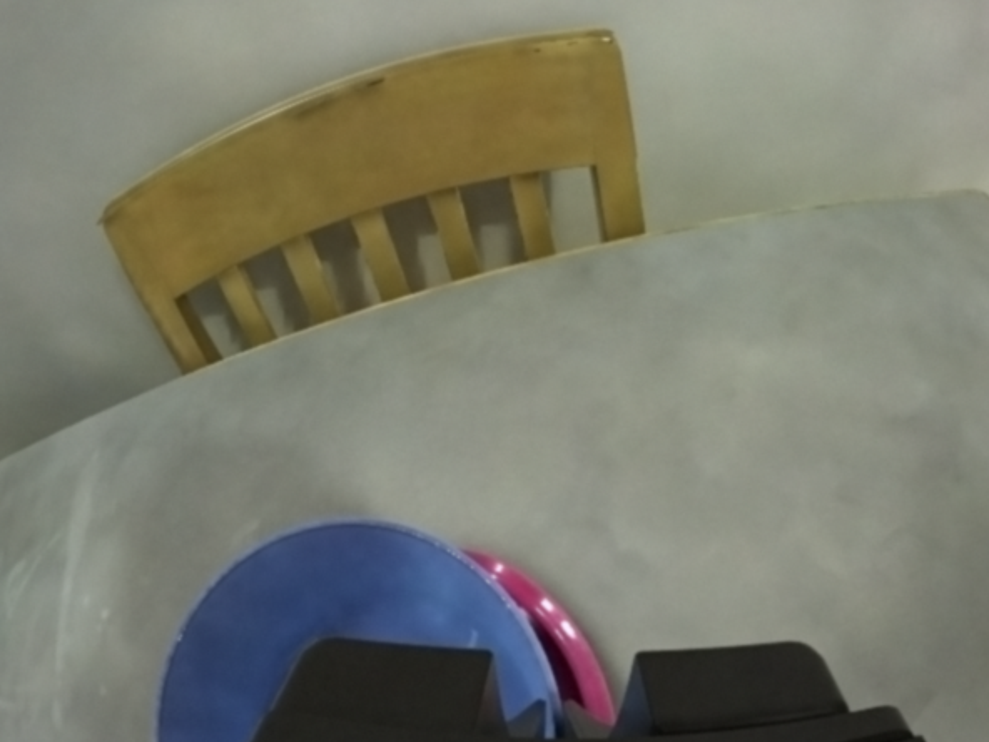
How much approach distance remains between the fingertips and the wooden chair near (286,176) (cm)?
27.0cm

how do i move the hand so it points straight at the wooden chair near (286,176), left/right and up/down
I need it in cm.
Left 20.2cm; up 18.5cm

